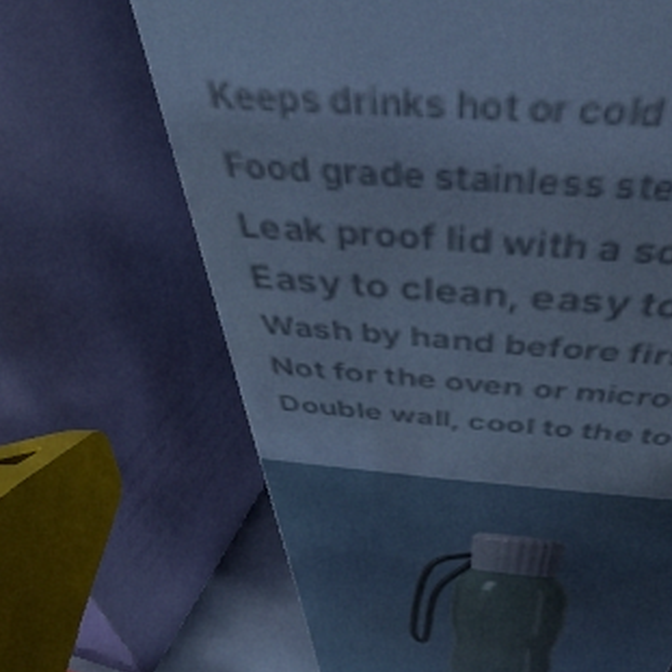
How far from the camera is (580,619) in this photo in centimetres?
12.4

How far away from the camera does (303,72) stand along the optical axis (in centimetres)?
6.6

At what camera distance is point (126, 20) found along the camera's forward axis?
14.1 centimetres

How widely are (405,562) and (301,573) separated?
1.01 inches

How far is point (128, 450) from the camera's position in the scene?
0.565 ft

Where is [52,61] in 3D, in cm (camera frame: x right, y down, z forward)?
(-5.3, -5.4, 12.7)

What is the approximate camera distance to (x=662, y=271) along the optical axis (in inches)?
2.71

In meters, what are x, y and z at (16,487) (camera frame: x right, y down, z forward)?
(-0.037, 0.018, 0.081)

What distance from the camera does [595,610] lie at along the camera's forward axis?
4.76 inches

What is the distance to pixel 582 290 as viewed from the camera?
7.3 centimetres

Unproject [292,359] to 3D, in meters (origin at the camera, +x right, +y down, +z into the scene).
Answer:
(-0.006, 0.004, 0.095)

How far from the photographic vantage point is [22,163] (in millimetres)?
125

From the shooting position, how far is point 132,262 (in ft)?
0.520
